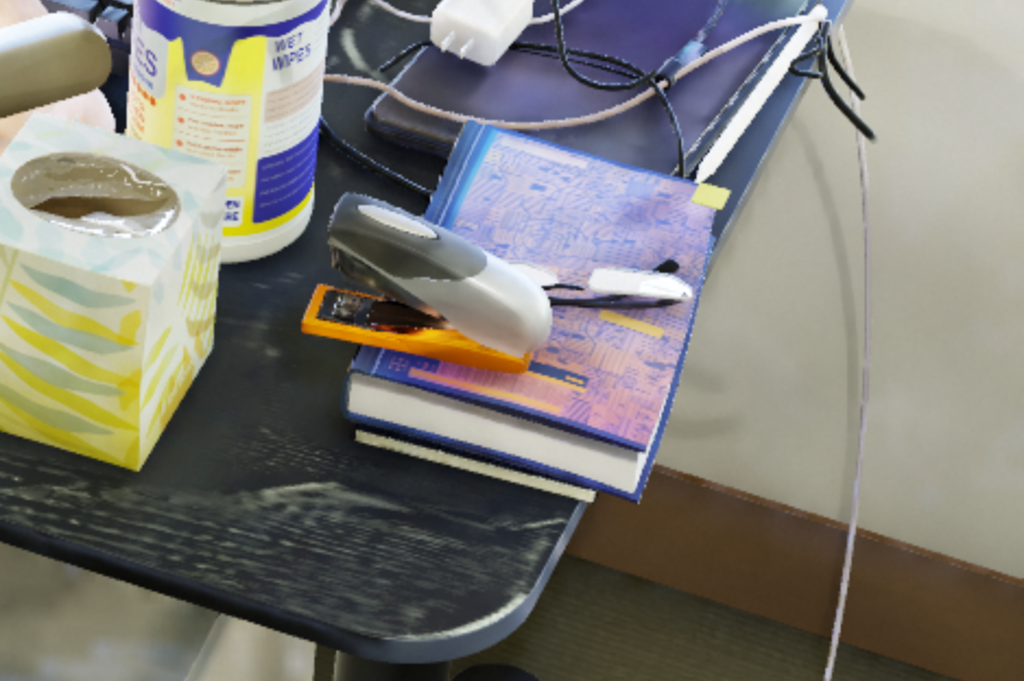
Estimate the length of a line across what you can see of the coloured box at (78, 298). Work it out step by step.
Actual span: about 16.9 cm
Opposite edges: (37, 440), (127, 135)
Span in the image = sqrt((127 - 37)^2 + (440 - 135)^2) = 318 px
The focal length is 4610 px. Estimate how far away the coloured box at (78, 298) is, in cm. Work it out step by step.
Depth = focal length * actual span / span in the image = 4610 * 16.9 / 318 = 245.0 cm
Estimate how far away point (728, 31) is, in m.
2.78
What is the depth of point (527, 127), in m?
2.69
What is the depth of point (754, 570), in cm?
345.1
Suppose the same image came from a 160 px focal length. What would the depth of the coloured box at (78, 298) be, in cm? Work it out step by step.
Depth = focal length * actual span / span in the image = 160 * 16.9 / 318 = 8.5 cm
